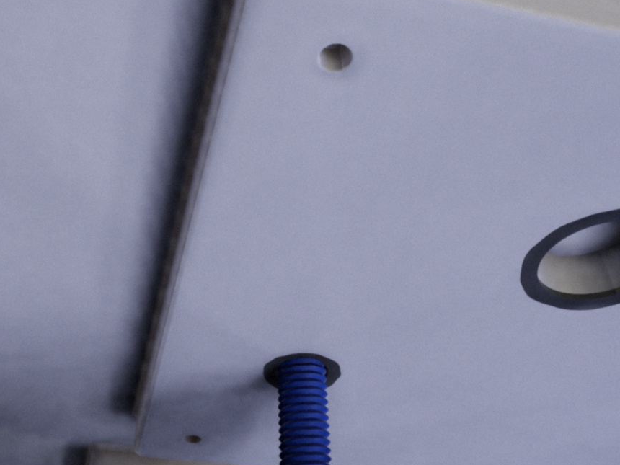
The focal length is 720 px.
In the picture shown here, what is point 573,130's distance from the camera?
0.272ft

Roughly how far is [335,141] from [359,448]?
8.1 centimetres

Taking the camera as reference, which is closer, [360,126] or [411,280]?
[360,126]

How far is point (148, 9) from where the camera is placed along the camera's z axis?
0.077 m

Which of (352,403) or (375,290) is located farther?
(352,403)

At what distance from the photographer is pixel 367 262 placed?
9.9 cm

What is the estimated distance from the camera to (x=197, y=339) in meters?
0.112

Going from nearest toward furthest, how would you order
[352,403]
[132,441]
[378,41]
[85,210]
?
[378,41]
[85,210]
[352,403]
[132,441]

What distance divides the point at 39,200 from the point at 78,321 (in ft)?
0.100

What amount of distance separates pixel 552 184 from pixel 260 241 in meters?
0.036

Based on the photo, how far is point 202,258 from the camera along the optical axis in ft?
0.317

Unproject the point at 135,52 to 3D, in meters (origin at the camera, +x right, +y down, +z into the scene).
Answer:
(-0.020, -0.021, 0.081)

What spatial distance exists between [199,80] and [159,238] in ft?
0.099

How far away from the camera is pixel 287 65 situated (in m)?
0.074

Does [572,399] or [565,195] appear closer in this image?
[565,195]

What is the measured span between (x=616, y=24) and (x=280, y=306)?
5.7 cm

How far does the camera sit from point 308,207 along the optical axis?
0.090 m

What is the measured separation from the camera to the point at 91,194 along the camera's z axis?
0.323ft

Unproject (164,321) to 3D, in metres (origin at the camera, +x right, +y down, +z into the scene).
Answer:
(-0.022, 0.014, 0.109)

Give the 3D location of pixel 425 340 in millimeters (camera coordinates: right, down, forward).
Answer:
(18, 17, 115)

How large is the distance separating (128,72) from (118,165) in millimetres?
16

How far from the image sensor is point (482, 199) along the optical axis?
91 millimetres

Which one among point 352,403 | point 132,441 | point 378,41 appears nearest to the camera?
point 378,41
